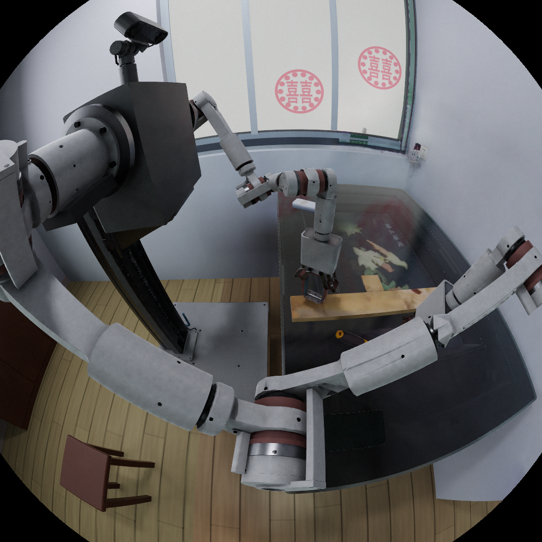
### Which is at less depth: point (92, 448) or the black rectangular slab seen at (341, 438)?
black rectangular slab seen at (341, 438)

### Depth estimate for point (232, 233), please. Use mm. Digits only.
1590

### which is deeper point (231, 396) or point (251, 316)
point (251, 316)

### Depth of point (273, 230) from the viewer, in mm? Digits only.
1571

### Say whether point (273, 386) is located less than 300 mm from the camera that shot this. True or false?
true

